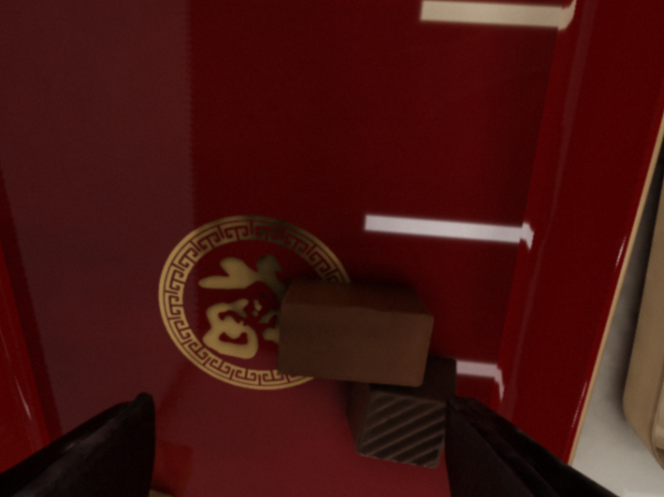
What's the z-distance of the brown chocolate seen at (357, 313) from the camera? Estimated at 10.0 centimeters.
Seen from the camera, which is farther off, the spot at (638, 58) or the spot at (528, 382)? The spot at (528, 382) sits farther back.
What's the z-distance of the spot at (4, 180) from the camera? Somewhere near 10.6 centimeters.
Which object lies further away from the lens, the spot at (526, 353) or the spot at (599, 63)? My answer is the spot at (526, 353).
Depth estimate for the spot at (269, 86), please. The camera is 9.4 centimeters from the spot at (269, 86).
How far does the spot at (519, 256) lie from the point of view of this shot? 10.9 centimeters from the camera.
